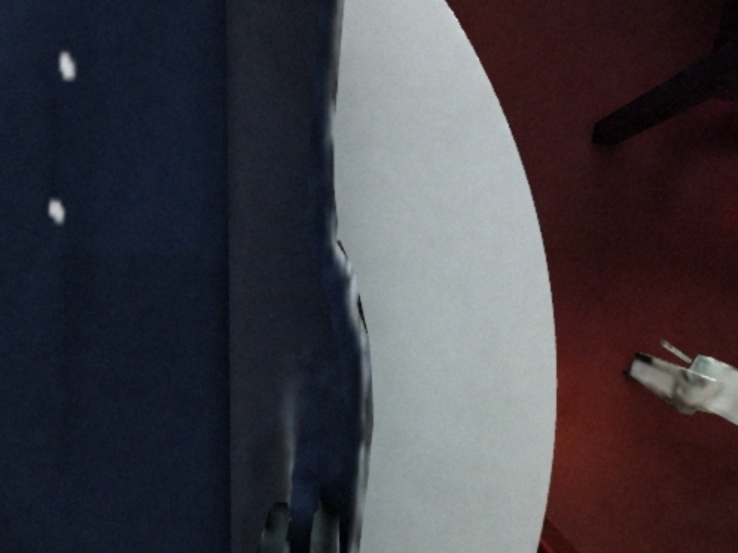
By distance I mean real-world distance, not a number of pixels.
The direct distance between pixel (170, 176) and pixel (153, 544) works out to 19.1 cm.
The direct distance between pixel (9, 268) and pixel (518, 277) works out to 28.1 cm.
The direct distance between pixel (386, 262) and pixel (61, 213) works out to 18.1 cm.
Judging by eye, pixel (518, 277) is 28.8 cm from the camera.
The scene depth at pixel (170, 176) is 25.2 cm.
